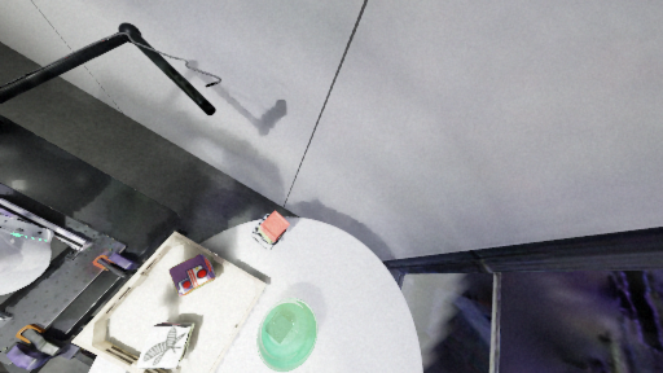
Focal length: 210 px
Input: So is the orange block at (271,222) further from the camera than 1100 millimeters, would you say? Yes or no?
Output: no
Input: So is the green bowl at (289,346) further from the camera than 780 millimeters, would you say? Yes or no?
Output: no
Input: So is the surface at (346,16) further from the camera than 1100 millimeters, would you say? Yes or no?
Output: no
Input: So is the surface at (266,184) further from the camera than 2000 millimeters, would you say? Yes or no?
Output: no
